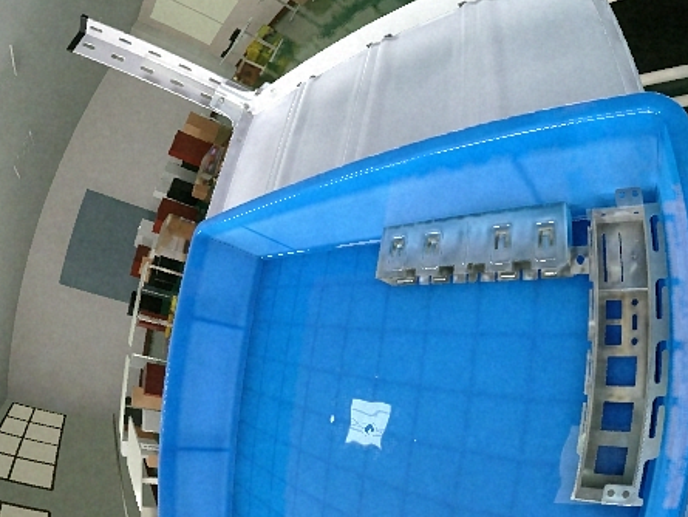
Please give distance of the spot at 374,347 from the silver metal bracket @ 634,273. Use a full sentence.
The vector from the spot at 374,347 to the silver metal bracket @ 634,273 has a length of 6.2in.
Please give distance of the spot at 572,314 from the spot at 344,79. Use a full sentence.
The vector from the spot at 572,314 to the spot at 344,79 has a length of 13.2in.
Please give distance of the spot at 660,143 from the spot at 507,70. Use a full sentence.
The vector from the spot at 660,143 to the spot at 507,70 has a length of 6.4in.
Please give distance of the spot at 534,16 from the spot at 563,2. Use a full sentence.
The vector from the spot at 534,16 to the spot at 563,2 has a length of 1.1in.
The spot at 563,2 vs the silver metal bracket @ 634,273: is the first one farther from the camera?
yes
